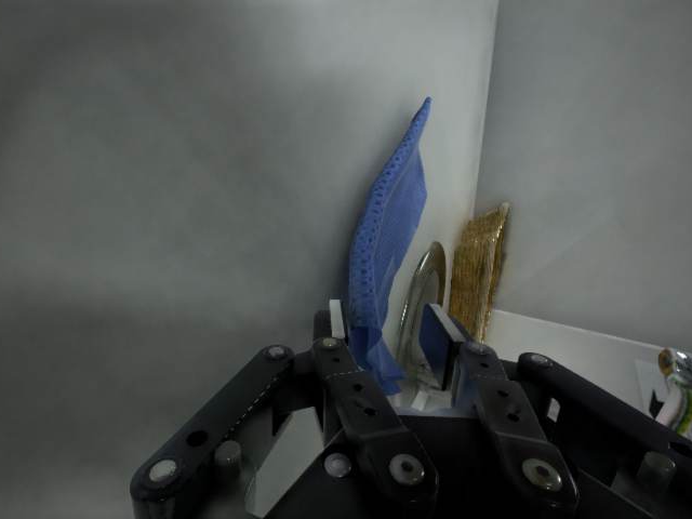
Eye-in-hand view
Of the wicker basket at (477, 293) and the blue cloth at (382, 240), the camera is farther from the wicker basket.
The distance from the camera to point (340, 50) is 6.5 in.
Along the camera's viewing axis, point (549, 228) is 24.0 in out.
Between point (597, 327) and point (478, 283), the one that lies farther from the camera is point (597, 327).
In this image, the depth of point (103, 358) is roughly 3.5 in.
